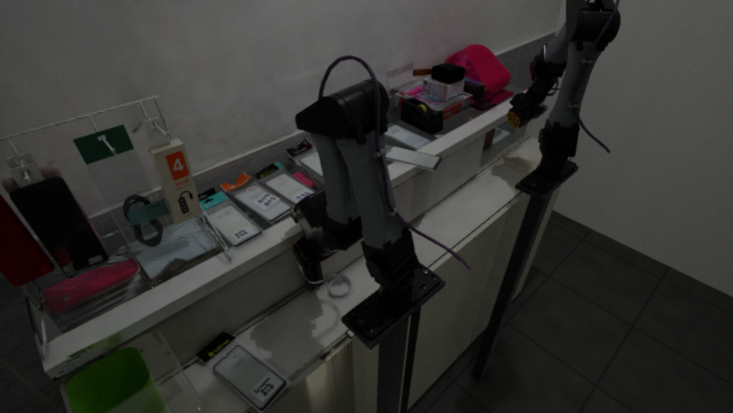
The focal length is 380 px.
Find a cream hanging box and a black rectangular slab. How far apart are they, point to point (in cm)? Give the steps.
Cream hanging box: pixel (171, 153), depth ≈ 74.1 cm
Black rectangular slab: pixel (58, 211), depth ≈ 63.8 cm
Difference across the image ≈ 17.4 cm
Depth difference = 74.1 - 63.8 = 10.3 cm
Straight-line distance = √(difference across the image² + depth difference²) = √(17.4² + 10.3²) = 20.2 cm
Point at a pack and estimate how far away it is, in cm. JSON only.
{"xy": [239, 356], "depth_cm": 87.5}
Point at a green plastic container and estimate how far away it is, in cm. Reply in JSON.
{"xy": [113, 390], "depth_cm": 71.7}
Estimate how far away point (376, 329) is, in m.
0.685
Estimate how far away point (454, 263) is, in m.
1.191
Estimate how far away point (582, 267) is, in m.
2.279
